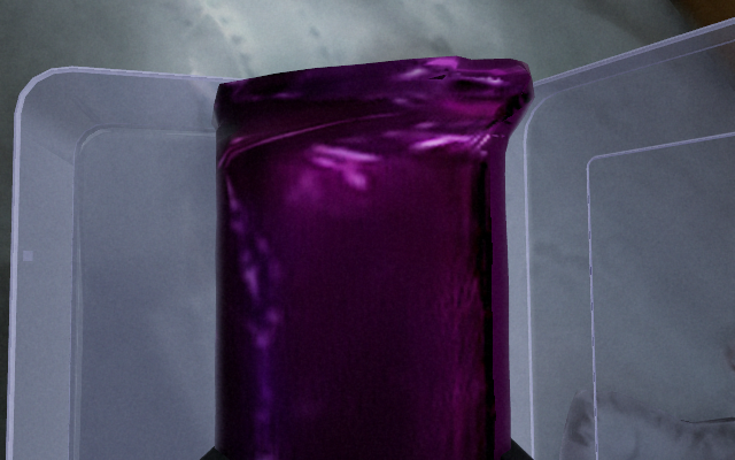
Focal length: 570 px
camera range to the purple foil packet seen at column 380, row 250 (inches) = 3.4
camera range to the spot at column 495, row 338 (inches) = 3.5
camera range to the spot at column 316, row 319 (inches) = 3.4
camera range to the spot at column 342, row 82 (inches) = 3.8
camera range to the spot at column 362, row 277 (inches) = 3.4
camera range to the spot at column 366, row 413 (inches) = 3.3
